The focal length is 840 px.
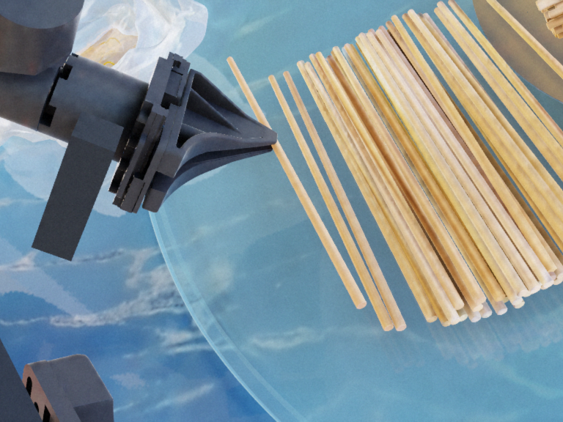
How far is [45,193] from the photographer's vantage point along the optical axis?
2.479 feet

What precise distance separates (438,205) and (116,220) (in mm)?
285

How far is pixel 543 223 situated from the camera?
21.26 inches

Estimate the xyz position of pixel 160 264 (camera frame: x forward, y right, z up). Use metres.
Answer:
(0.668, -0.097, -0.043)

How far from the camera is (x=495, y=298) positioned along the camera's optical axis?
0.52 m

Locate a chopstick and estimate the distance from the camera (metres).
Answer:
(542, 203), 0.539 metres

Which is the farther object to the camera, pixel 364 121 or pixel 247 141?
pixel 364 121

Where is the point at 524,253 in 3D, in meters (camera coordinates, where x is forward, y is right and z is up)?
(0.519, 0.151, -0.027)

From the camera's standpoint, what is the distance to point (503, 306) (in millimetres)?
517

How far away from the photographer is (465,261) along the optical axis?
545 mm

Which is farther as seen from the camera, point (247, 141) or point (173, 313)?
point (173, 313)

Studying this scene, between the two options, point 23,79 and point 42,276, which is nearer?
point 23,79

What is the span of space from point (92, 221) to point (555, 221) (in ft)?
1.26

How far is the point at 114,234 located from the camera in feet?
2.30

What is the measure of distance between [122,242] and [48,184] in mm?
116

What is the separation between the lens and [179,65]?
57.1 cm

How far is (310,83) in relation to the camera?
0.67 meters
